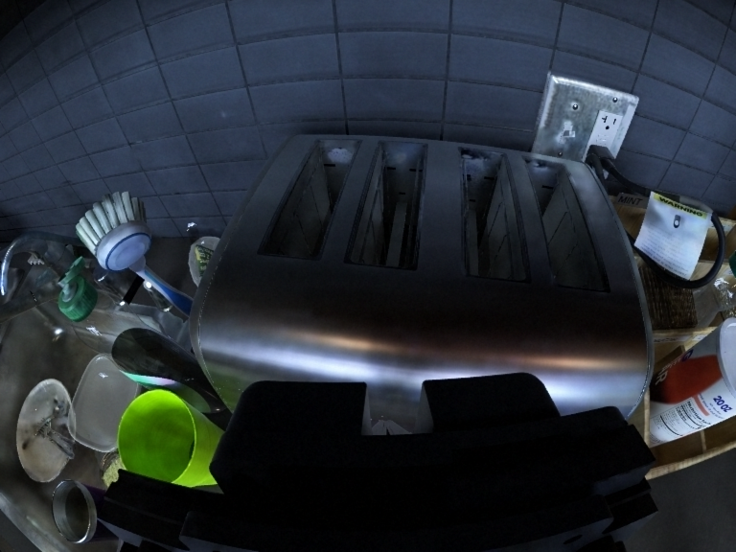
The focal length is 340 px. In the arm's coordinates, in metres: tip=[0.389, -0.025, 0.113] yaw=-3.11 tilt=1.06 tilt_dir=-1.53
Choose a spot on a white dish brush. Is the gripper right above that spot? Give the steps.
White dish brush: at (126, 242)
Where the gripper would land: (385, 442)
Offset right in the picture ≈ -0.175 m
Offset up in the picture ≈ 0.105 m
Picture right, in the arm's axes = (cos(yaw), sin(yaw)) = (cos(-3.11), sin(-3.11)) = (-1.000, -0.032)
Picture up, in the arm's axes = (-sin(yaw), cos(yaw)) = (0.032, -1.000)
Move = offset right · picture right + offset up · picture up = -0.175 · (-1.000, -0.032) + 0.105 · (0.032, -1.000) = (0.178, -0.099) m
Target = tip + move = (0.389, -0.025) + (0.178, -0.099) = (0.567, -0.124) m
Length of the move = √(0.178² + (-0.099)²) = 0.204 m
Lined up (within 0.02 m)? 0.204 ≥ 0.02, so no
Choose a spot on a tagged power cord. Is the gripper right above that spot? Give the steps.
Tagged power cord: at (682, 230)
Where the gripper would land: (385, 442)
Offset right in the picture ≈ 0.270 m
Offset up in the picture ≈ 0.121 m
Picture right, in the arm's axes = (cos(yaw), sin(yaw)) = (cos(-3.11), sin(-3.11)) = (-1.000, -0.032)
Picture up, in the arm's axes = (-sin(yaw), cos(yaw)) = (0.032, -1.000)
Move = offset right · picture right + offset up · picture up = 0.270 · (-1.000, -0.032) + 0.121 · (0.032, -1.000) = (-0.266, -0.130) m
Target = tip + move = (0.389, -0.025) + (-0.266, -0.130) = (0.123, -0.155) m
Length of the move = √((-0.266)² + (-0.130)²) = 0.296 m
Lined up (within 0.02 m)? 0.296 ≥ 0.02, so no
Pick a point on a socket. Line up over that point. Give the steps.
Socket: at (569, 122)
Where the gripper would land: (385, 442)
Offset right in the picture ≈ 0.199 m
Offset up in the picture ≈ 0.256 m
Picture right, in the arm's axes = (cos(yaw), sin(yaw)) = (cos(-3.11), sin(-3.11)) = (-1.000, -0.032)
Picture up, in the arm's axes = (-sin(yaw), cos(yaw)) = (0.032, -1.000)
Move = offset right · picture right + offset up · picture up = 0.199 · (-1.000, -0.032) + 0.256 · (0.032, -1.000) = (-0.191, -0.262) m
Target = tip + move = (0.389, -0.025) + (-0.191, -0.262) = (0.198, -0.287) m
Length of the move = √((-0.191)² + (-0.262)²) = 0.324 m
Lined up already (within 0.02 m)? 0.324 ≥ 0.02, so no
